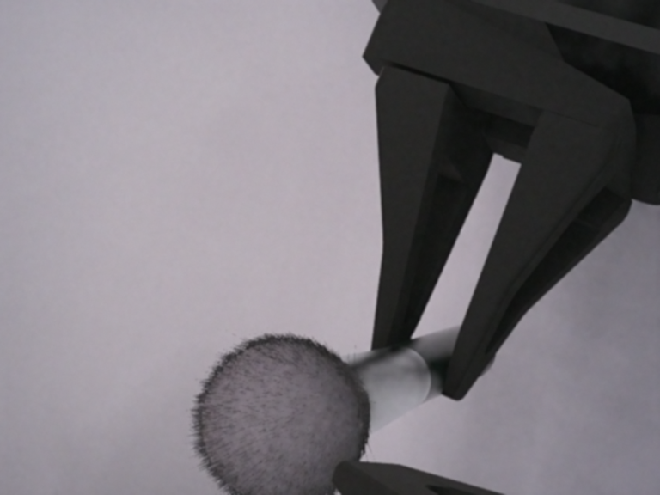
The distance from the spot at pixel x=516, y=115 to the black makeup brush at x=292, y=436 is 0.130 meters.
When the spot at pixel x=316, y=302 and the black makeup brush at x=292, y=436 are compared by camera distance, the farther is the spot at pixel x=316, y=302.
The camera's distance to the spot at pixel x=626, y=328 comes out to 0.523 meters.
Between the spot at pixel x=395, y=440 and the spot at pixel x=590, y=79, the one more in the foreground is the spot at pixel x=590, y=79.
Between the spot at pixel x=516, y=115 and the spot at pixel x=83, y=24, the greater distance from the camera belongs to the spot at pixel x=83, y=24.
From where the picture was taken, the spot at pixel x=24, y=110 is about 0.537 meters away.
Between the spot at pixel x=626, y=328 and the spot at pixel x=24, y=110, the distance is 0.275 meters.
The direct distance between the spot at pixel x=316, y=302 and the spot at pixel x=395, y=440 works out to 0.067 meters.
